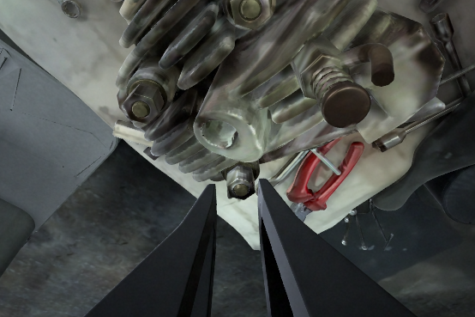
**How far does the dark grey guard plate at column 450, row 139 sit to either side of the jaws? Tell me briefly.**
Close to 251 millimeters right.

**Horizontal alignment with point column 219, row 210 requires moving which way, left or right? Tell me briefly.**
left

**How far across, left or right, is point column 321, row 193 from the jaws? Tell me briefly.**
Best guess: 123 millimeters right.

**Looking down the gripper's axis, how far ahead of the tips is the dark grey guard plate at column 450, row 139? Tell me briefly.**
Estimated 194 millimeters.

**Robot, how far forward along the gripper's axis is point column 321, row 193 from your fingertips? Tell me briefly.**
Roughly 210 millimeters ahead of the tips.

**From where this photo was taken, how far away is point column 219, row 210? Tell me briefly.**
Roughly 445 millimeters from the viewpoint.

